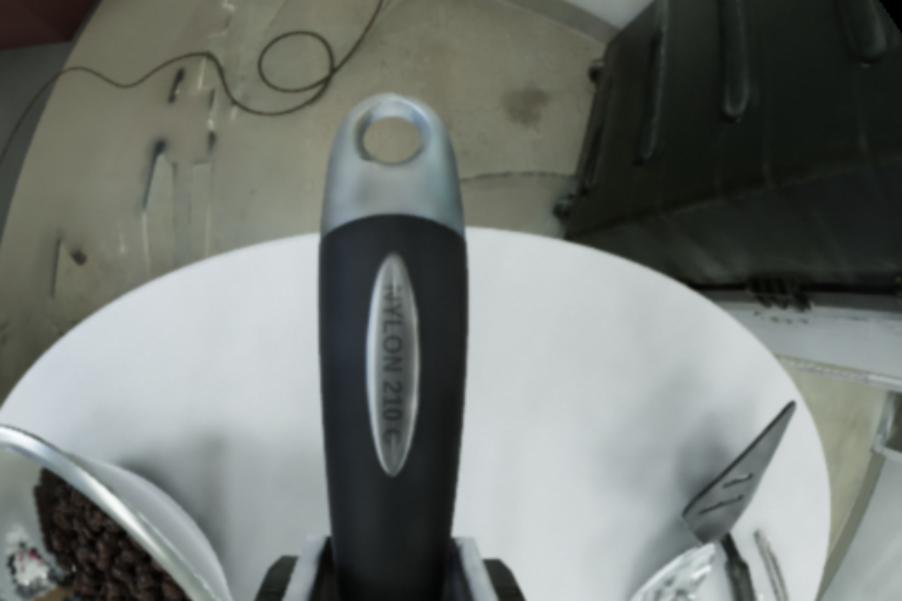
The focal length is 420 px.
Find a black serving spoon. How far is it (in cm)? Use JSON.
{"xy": [408, 239], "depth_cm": 7.0}
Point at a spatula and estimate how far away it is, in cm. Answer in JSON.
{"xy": [716, 526], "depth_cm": 17.8}
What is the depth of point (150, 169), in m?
0.850
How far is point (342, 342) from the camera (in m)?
0.073
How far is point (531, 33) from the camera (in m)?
0.817
